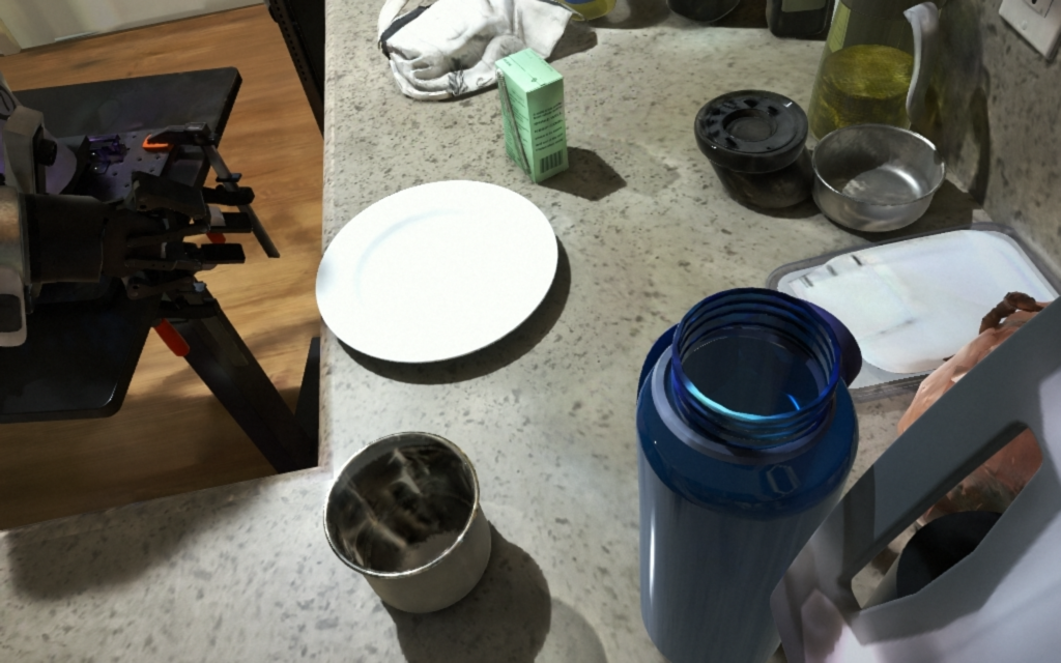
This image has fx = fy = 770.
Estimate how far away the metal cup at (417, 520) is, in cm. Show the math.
Real span ~ 12.0 cm
Edge pixels: (350, 457), (479, 579)
Apparent span = sqrt((479 - 350)**2 + (579 - 457)**2) = 178 px
Depth = focal length * real span / apparent span = 770 * 12.0 / 178 = 51.9 cm
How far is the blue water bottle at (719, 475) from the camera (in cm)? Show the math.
Real span ~ 8.5 cm
Edge pixels: (638, 477), (850, 472)
Apparent span = sqrt((850 - 638)**2 + (477 - 472)**2) = 212 px
Depth = focal length * real span / apparent span = 770 * 8.5 / 212 = 30.9 cm
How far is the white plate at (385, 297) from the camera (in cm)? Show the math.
Real span ~ 22.1 cm
Edge pixels: (320, 310), (554, 232)
Apparent span = sqrt((554 - 320)**2 + (310 - 232)**2) = 247 px
Depth = focal length * real span / apparent span = 770 * 22.1 / 247 = 68.9 cm
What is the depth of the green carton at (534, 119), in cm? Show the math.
Real span ~ 12.5 cm
Edge pixels: (525, 49), (543, 180)
Apparent span = sqrt((543 - 525)**2 + (180 - 49)**2) = 132 px
Depth = focal length * real span / apparent span = 770 * 12.5 / 132 = 72.9 cm
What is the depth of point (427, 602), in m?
0.505
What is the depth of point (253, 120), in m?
2.433
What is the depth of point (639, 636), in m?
0.496
